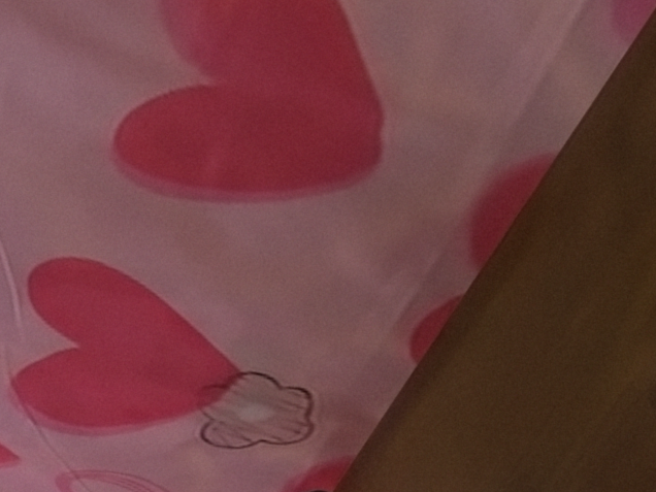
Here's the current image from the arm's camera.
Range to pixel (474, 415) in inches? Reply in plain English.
15.6 inches.
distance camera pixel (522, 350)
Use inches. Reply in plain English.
About 14.5 inches.
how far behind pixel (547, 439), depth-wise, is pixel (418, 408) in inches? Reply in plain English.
Looks like 5.2 inches.
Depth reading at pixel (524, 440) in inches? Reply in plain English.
Around 13.7 inches.
